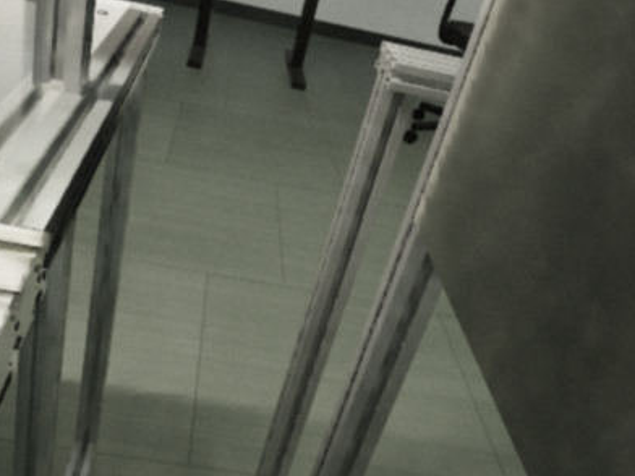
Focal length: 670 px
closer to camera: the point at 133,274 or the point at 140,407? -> the point at 140,407
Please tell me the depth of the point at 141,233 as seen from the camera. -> approximately 172 centimeters
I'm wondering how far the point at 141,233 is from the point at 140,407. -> approximately 62 centimeters
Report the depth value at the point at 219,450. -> approximately 117 centimeters
